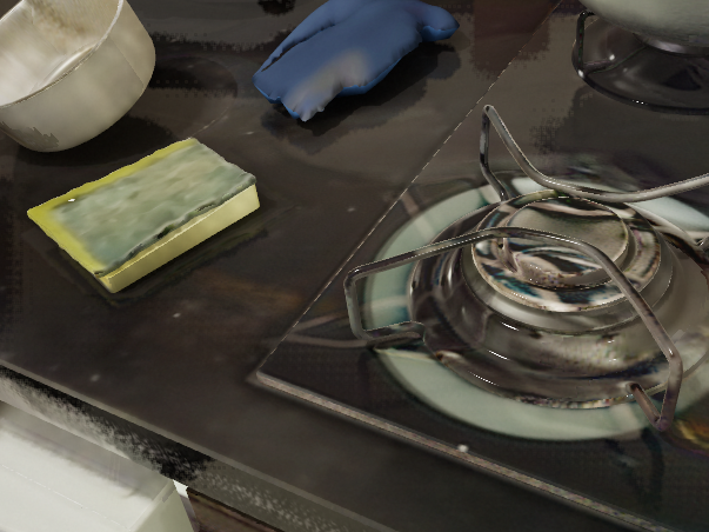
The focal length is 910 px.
- Say the depth of point [468, 314]. I need it in cm. Digits only.
= 43.8
- Along the viewing direction, how far away is point [365, 372] (cm)? Digits only.
= 43.4
- For this photo, is the stove burner at [575, 320] or the blue cloth at [355, 33] closer to the camera?
= stove burner
- I'd like the distance from the camera to the pan stand at [567, 241]. I need it in cm. Digits only.
= 41.1
- Quick one: depth of the metal saucepan at [40, 98] (cm)? Digits only.
= 57.5
- Let me know the depth of point [242, 317]. I need it in cm. Digits only.
= 48.4
- Please report the distance between the lens and point [668, 303]. I need it in cm. Digits only.
= 42.4
- What's the camera depth reading for point [620, 501] (cm)? Digits only.
= 36.6
